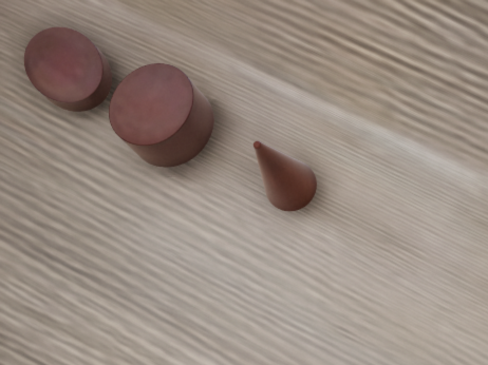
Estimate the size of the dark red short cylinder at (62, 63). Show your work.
True size ≈ 4.4 cm
Edge pixels: (34, 35), (101, 102)
Size in the image = √((101 − 34)² + (102 − 35)²) = 95 px
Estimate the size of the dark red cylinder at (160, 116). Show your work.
True size ≈ 4.0 cm
Edge pixels: (129, 147), (193, 84)
Size in the image = √((193 − 129)² + (147 − 84)²) = 90 px
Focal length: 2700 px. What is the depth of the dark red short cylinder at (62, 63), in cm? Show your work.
Distance = focal length × true size / size in the image = 2700 × 4.4 / 95 = 125.1 cm
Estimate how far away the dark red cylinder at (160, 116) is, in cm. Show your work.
Distance = focal length × true size / size in the image = 2700 × 4.0 / 90 = 120.0 cm
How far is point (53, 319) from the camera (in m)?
1.24
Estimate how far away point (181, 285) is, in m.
1.24
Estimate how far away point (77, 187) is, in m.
1.26
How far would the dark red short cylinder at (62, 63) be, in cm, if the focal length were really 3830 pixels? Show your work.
Distance = focal length × true size / size in the image = 3830 × 4.4 / 95 = 177.4 cm
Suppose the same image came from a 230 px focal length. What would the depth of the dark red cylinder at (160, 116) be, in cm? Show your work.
Distance = focal length × true size / size in the image = 230 × 4.0 / 90 = 10.2 cm
